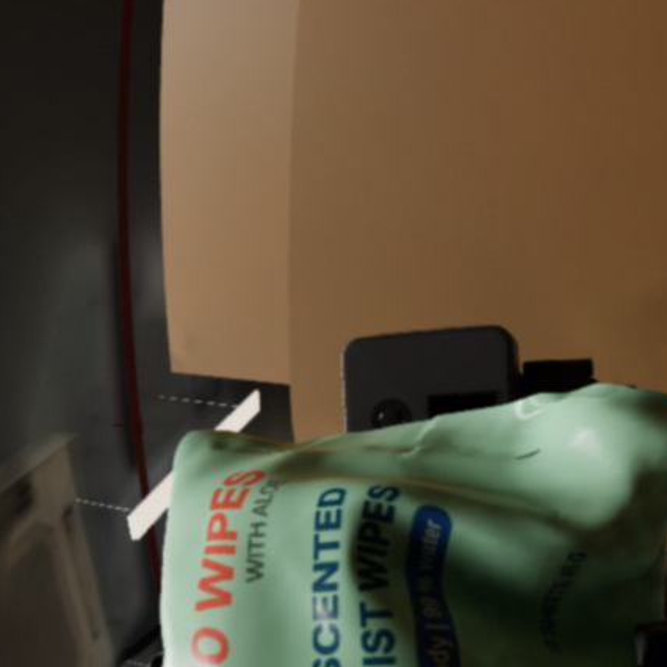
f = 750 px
| depth gap the spot at pixel (x=310, y=451) vs the spot at pixel (x=589, y=432) | 0.022 m |
| distance camera to the spot at pixel (x=168, y=608) | 0.098 m |
| nearest pick (the spot at pixel (x=338, y=221), the spot at pixel (x=290, y=636)) | the spot at pixel (x=290, y=636) |
